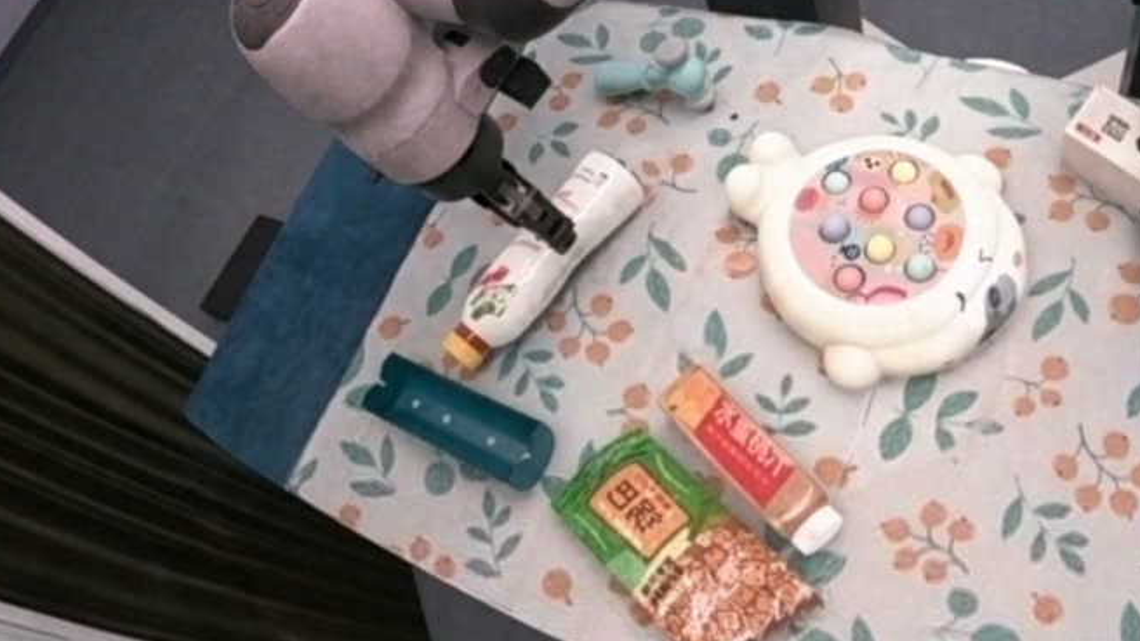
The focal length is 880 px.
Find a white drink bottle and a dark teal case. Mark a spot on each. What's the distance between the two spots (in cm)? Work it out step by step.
White drink bottle: at (529, 259), depth ≈ 73.1 cm
Dark teal case: at (398, 370), depth ≈ 75.8 cm
Difference across the image ≈ 16.1 cm
Depth difference = 75.8 − 73.1 = 2.7 cm
Total distance = √(difference across the image² + depth difference²) = √(16.1² + 2.7²) = 16.3 cm
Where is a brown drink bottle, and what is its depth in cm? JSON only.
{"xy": [775, 499], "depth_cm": 59.4}
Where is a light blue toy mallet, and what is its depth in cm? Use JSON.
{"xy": [624, 80], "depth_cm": 84.2}
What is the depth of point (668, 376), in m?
0.711
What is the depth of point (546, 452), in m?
0.691
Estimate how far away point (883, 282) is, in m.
0.649
